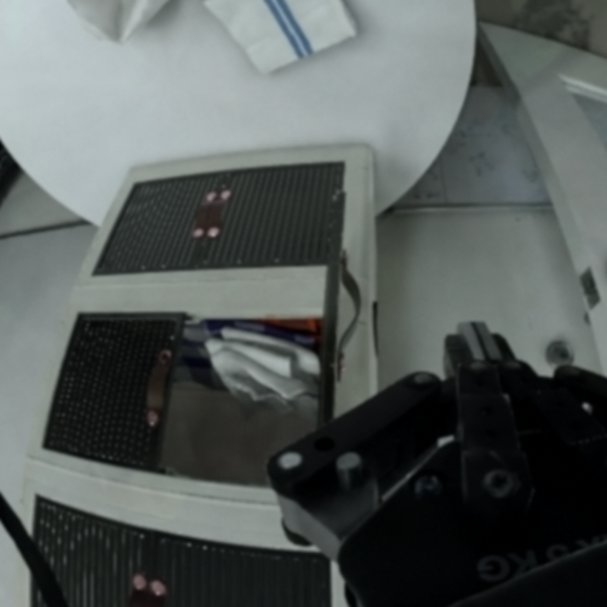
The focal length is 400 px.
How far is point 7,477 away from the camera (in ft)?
2.47

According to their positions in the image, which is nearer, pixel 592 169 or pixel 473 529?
pixel 473 529

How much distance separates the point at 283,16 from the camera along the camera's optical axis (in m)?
0.41

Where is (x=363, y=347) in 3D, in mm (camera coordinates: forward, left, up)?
(431, -65, -49)

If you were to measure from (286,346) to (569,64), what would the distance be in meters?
1.09

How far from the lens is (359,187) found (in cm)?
55.6

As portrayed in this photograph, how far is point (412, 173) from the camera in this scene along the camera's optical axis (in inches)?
25.71

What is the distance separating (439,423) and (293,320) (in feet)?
1.32

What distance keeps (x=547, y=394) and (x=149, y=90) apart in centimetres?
67.6

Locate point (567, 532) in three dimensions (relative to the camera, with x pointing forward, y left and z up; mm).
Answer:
(52, -45, -43)

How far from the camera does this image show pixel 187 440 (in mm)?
713

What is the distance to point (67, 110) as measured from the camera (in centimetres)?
58.8

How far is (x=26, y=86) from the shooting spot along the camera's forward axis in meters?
0.54

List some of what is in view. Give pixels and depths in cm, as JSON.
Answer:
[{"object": "white towels", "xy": [276, 363], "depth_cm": 48.8}]

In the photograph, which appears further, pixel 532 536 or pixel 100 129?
pixel 100 129

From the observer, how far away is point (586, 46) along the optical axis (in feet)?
2.89

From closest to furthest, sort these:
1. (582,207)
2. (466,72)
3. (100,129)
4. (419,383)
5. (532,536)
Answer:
(532,536), (419,383), (466,72), (582,207), (100,129)

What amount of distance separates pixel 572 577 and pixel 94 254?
68.9 cm
